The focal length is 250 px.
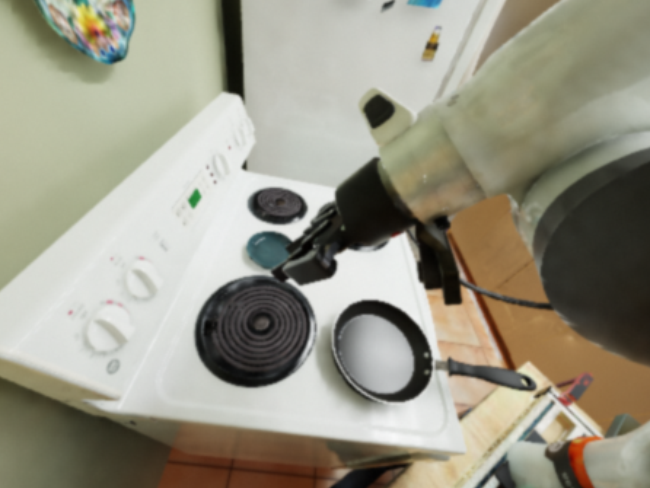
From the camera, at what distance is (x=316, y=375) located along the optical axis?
466 mm

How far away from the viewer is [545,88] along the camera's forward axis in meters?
0.148

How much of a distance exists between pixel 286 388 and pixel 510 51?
0.503 meters

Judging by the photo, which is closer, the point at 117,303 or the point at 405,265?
the point at 117,303

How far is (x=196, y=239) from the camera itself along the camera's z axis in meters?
0.463

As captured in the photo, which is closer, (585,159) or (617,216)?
(617,216)

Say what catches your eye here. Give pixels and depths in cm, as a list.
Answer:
- black frying pan (408, 364): 51.1 cm
- small stove burner coil (289, 201): 81.4 cm
- stove knob (142, 284): 32.0 cm

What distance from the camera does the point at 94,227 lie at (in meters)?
0.299

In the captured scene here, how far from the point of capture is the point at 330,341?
1.702ft

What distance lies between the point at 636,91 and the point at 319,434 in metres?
0.497

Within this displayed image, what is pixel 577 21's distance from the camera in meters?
0.142

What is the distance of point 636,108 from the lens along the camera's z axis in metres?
0.147

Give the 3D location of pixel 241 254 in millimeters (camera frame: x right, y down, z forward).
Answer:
(-221, 28, 632)

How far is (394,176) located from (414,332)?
1.474ft

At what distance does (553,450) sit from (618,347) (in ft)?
1.966

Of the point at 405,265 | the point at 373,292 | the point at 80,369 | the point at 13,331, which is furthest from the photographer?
the point at 405,265

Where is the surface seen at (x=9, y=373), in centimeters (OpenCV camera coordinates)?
(-31.5, 13.0, 22.1)

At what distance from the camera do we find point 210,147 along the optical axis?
1.789 ft
